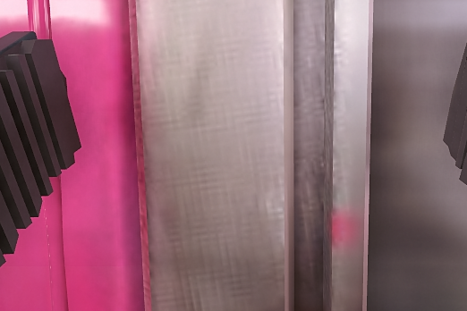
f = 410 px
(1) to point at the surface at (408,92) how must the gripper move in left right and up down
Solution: right 1.5 inches, then down 0.4 inches
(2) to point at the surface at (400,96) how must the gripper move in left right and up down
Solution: right 1.4 inches, then down 0.4 inches
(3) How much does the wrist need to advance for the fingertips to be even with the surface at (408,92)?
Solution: approximately 0.8 inches
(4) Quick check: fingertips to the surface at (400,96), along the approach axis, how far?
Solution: approximately 0.8 inches
